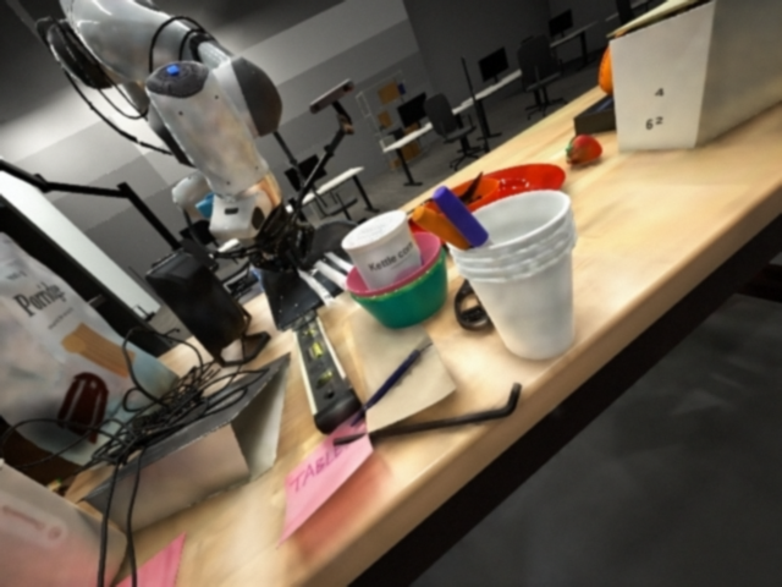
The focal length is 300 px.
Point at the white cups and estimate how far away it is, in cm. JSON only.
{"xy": [533, 310], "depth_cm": 19.7}
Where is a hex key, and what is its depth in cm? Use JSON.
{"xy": [423, 427], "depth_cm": 22.0}
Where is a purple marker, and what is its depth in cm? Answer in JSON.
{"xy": [457, 215], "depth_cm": 16.2}
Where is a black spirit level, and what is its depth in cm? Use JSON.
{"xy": [324, 393], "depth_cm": 28.7}
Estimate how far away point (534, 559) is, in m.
0.881
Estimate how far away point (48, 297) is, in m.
0.374
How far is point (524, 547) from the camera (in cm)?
91.1
